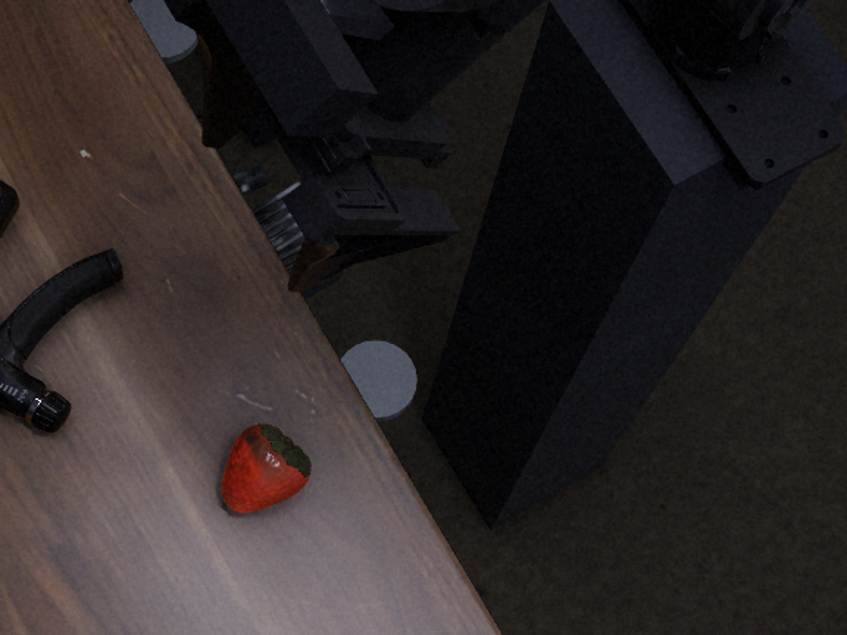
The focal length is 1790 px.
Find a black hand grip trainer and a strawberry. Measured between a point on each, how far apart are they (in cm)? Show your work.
Black hand grip trainer: at (49, 299), depth ≈ 96.5 cm
Strawberry: at (262, 471), depth ≈ 92.9 cm
Offset in the image plane ≈ 14.9 cm
Depth offset = 96.5 − 92.9 = 3.6 cm
Straight-line distance = √(offset in the image plane² + depth offset²) = √(14.9² + 3.6²) = 15.3 cm
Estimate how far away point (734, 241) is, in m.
1.29
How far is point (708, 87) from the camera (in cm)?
106.5
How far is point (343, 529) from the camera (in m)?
0.96
